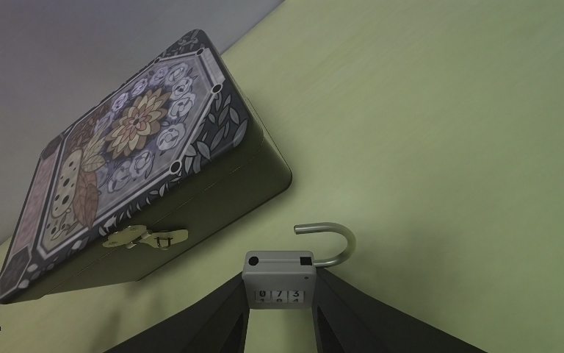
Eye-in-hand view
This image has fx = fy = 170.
Query: Determine the left-right offset of the printed metal box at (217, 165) from the fingertips. Measure in centimetres.
Result: Estimate: 2.8 centimeters to the left.
Query: What's the approach-axis offset to the printed metal box from the fingertips, in centimetres?
Result: About 0.9 centimeters, forward only.
